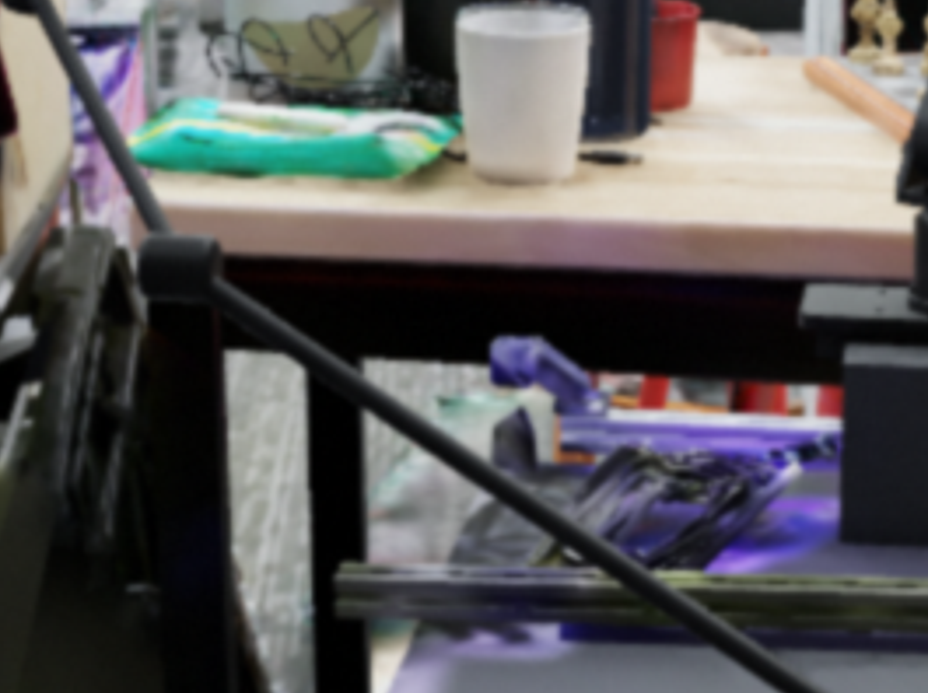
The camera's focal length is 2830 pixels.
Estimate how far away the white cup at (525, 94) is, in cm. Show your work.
Real size ≈ 9.3 cm
Endpoints: (458, 94), (583, 94)
Apparent size = 583 - 458 = 125 px
Depth = focal length · real size / apparent size = 2830 · 9.3 / 125 = 210.6 cm
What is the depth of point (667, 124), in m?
2.349
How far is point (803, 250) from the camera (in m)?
2.058
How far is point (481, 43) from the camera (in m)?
2.094
